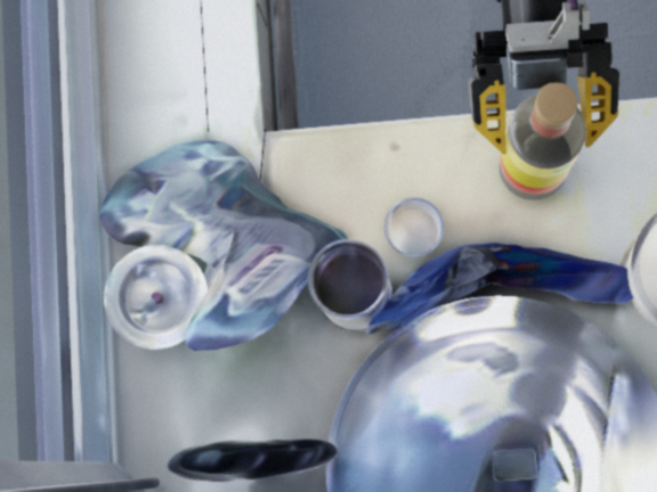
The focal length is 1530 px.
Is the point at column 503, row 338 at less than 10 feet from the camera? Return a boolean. True
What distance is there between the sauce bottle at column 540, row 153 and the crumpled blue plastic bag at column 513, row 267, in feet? ~0.5 feet
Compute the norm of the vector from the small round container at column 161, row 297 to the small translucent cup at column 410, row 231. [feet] Best guess: 0.7 feet.
